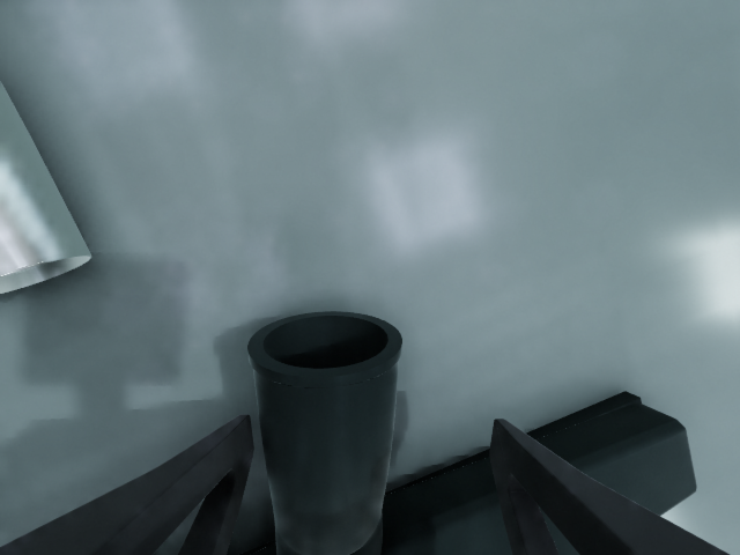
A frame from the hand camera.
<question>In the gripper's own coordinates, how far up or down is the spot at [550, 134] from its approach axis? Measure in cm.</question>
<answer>Up 8.5 centimetres.</answer>
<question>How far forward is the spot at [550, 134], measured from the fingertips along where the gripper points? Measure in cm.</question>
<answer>7.7 centimetres.</answer>
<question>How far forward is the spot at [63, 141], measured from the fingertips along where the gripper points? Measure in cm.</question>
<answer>3.7 centimetres.</answer>
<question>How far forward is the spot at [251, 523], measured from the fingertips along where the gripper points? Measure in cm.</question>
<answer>1.1 centimetres.</answer>
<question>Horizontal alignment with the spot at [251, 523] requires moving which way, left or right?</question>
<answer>Left.</answer>
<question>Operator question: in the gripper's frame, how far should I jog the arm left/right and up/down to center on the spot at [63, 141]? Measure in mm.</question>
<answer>Left 100 millimetres; up 82 millimetres.</answer>
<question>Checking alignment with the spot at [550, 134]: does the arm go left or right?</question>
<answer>Right.</answer>
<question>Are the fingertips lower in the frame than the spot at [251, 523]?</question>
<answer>No.</answer>
